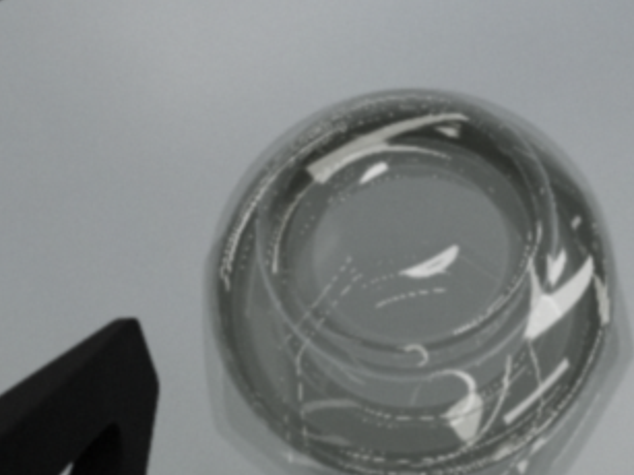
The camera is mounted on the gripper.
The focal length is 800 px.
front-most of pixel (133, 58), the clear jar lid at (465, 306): The clear jar lid at (465, 306).
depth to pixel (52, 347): 35.1 cm.
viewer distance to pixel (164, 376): 34.0 cm.
